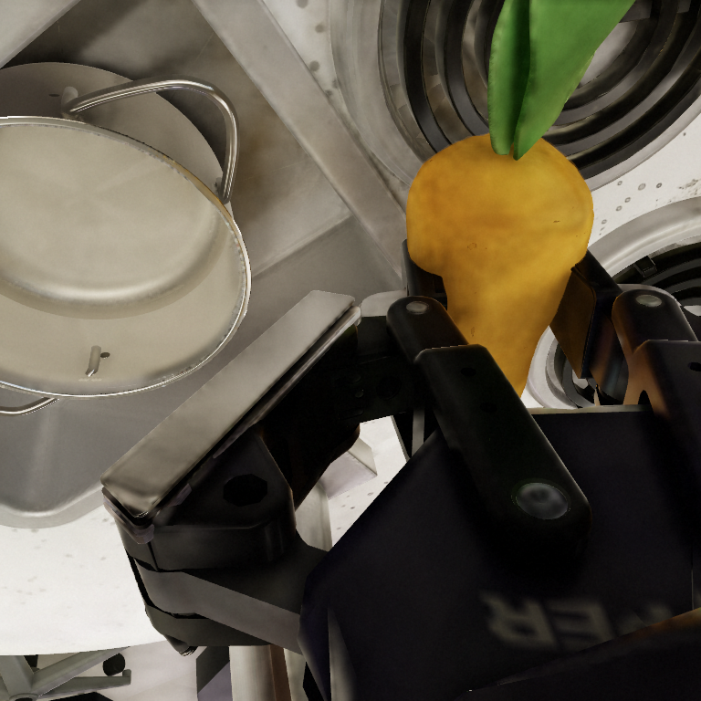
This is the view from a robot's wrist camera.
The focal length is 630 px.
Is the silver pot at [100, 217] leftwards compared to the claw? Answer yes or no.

Yes.

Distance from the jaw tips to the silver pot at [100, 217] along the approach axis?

11.1 centimetres in the pointing direction.

